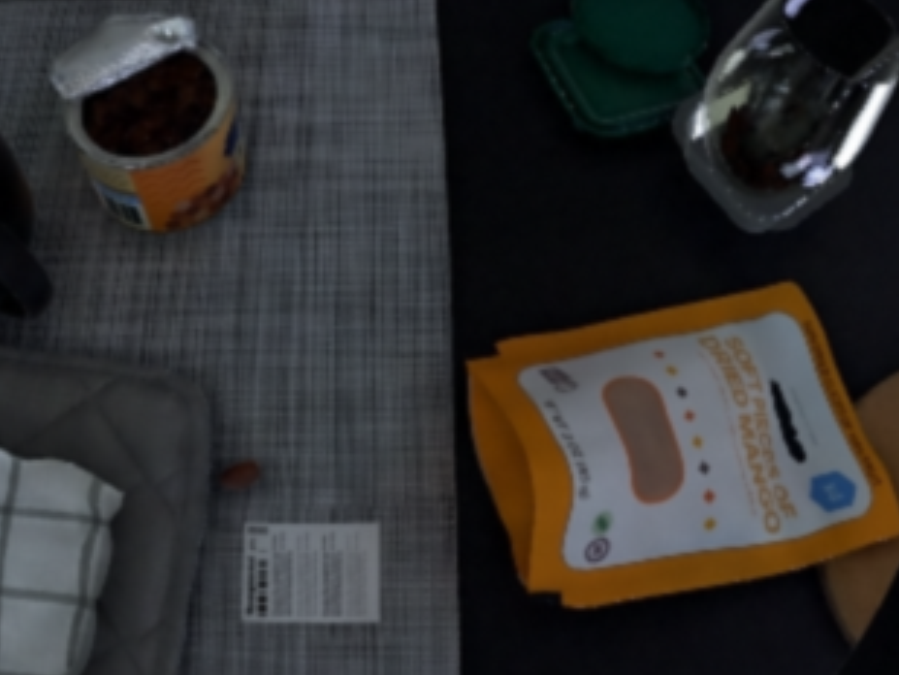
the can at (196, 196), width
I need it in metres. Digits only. 0.08
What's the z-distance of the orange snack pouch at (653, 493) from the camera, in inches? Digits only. 15
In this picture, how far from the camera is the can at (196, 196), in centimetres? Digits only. 45
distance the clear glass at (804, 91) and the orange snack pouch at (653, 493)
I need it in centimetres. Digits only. 19
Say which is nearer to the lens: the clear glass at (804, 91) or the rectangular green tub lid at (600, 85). clear glass
